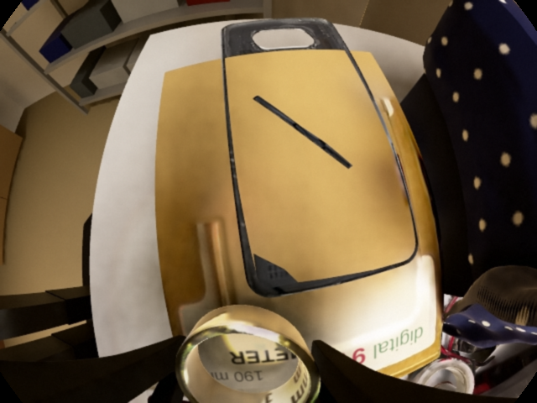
What move in the plane perpendicular to the gripper's axis makes the tool tip face the thin black strip located at [340, 159] head-on in inches? right 1.5 in, then up 2.9 in
The cardboard box located at [191, 149] is the target. How far do I shift sideways and vertically to align in inches? left 1.1 in, then up 3.1 in
Could you tell me the side and height adjustment to line the gripper up with the white tape roll located at [452, 366] in inches? right 6.3 in, then down 3.2 in
the depth at the cardboard box located at [191, 149] in inches? ~3.7 in
